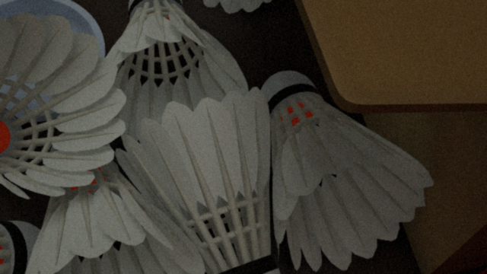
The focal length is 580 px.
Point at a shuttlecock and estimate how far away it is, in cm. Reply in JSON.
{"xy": [88, 102], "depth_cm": 19.6}
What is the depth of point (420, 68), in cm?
10.6
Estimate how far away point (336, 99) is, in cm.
10.0
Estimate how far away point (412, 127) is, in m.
0.20
